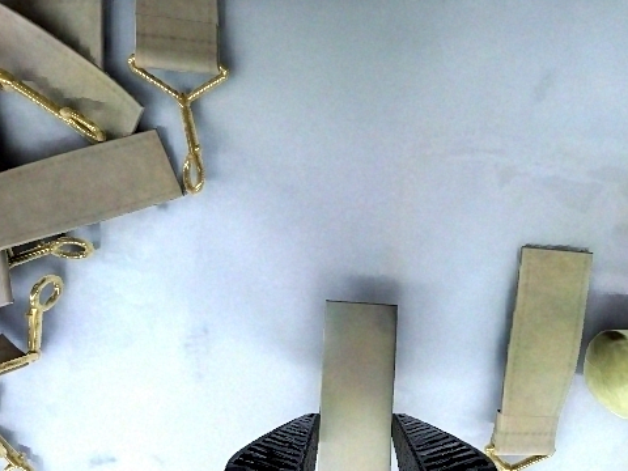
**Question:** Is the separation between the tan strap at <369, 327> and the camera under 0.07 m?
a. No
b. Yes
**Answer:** a.

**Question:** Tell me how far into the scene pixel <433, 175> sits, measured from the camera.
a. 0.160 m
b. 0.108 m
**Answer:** a.

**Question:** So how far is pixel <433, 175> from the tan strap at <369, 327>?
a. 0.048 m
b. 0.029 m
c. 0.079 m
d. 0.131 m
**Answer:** c.

